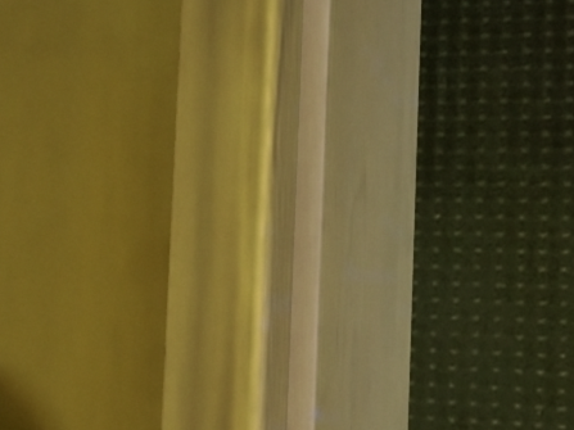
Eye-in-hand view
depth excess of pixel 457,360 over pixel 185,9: 94.0 centimeters.
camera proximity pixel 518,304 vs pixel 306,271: Pixel 306,271.
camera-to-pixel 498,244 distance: 112.3 centimeters.
